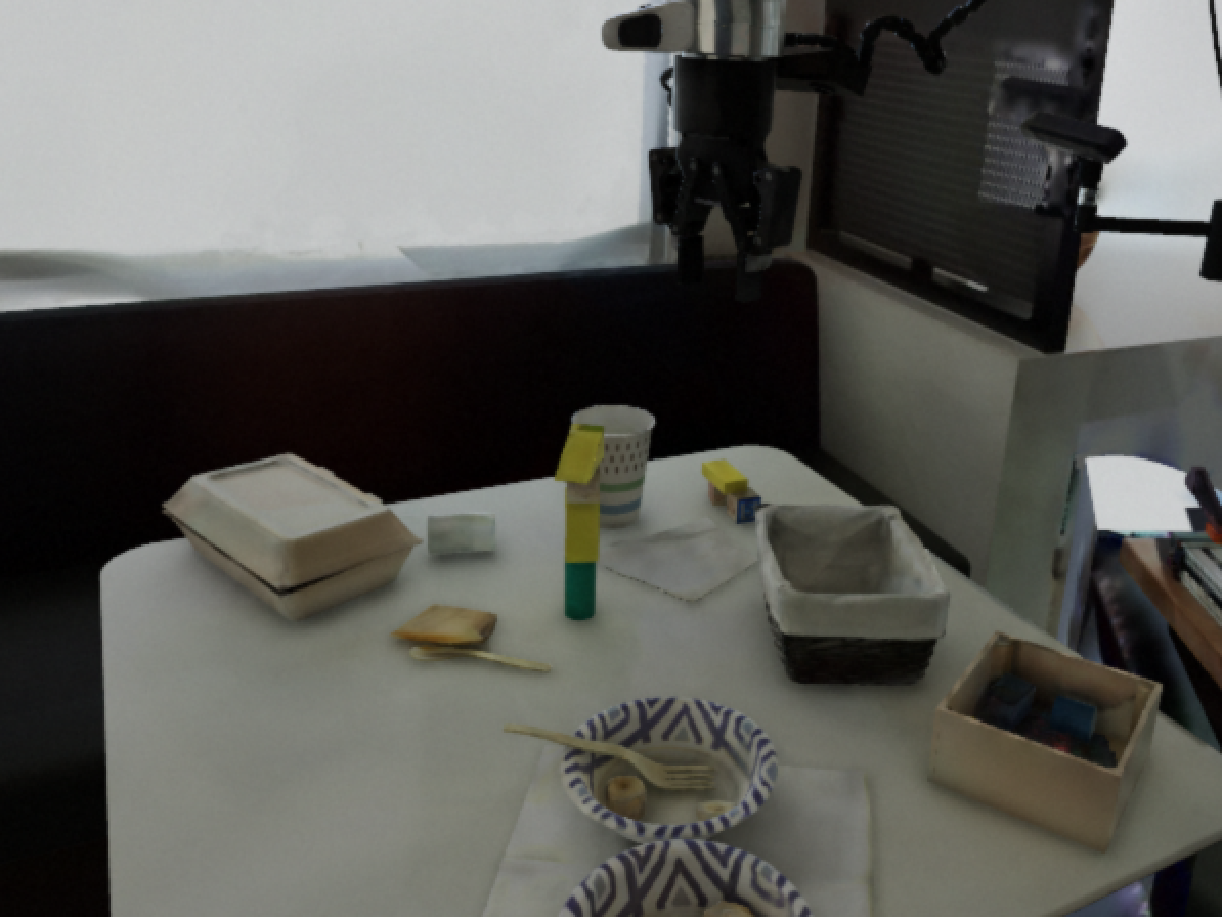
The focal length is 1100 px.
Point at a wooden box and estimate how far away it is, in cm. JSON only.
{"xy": [1069, 813], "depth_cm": 76.5}
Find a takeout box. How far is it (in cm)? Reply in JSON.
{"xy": [312, 561], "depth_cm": 95.8}
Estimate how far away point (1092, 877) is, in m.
0.739
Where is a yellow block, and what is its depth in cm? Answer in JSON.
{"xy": [574, 467], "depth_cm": 94.0}
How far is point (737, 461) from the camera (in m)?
1.371
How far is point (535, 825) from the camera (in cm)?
75.1
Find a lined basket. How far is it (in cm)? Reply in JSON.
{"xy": [881, 584], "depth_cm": 105.2}
